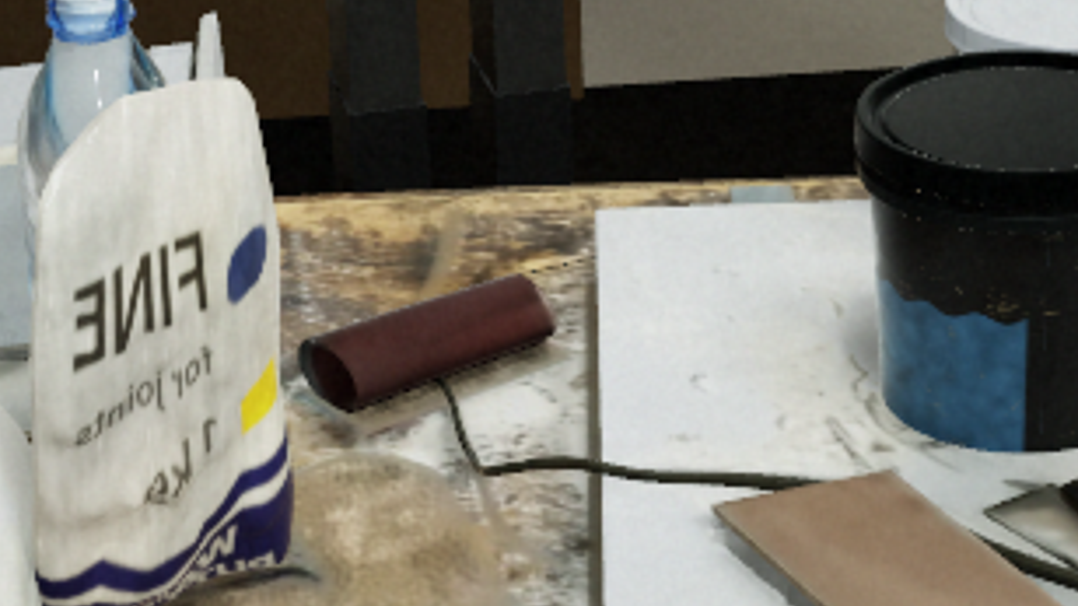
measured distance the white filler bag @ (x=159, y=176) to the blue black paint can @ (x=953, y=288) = 1.0 ft
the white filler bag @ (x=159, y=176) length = 0.6 ft
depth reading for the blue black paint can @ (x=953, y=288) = 4.1 ft
